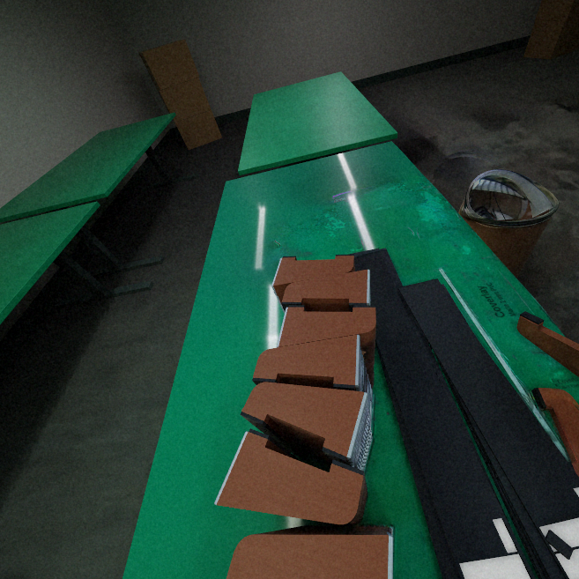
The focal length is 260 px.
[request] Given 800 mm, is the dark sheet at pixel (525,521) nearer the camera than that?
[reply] Yes.
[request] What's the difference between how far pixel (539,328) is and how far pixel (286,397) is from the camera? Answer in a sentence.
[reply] Pixel (539,328) is more remote from the camera than pixel (286,397) by 144 mm.
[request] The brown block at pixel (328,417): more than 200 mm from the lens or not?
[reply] Yes.
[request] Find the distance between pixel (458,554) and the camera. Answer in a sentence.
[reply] The camera sees pixel (458,554) at a depth of 347 mm.
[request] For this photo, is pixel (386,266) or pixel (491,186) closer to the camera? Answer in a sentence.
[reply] Of pixel (491,186) and pixel (386,266), the one nearer the lens is pixel (386,266).
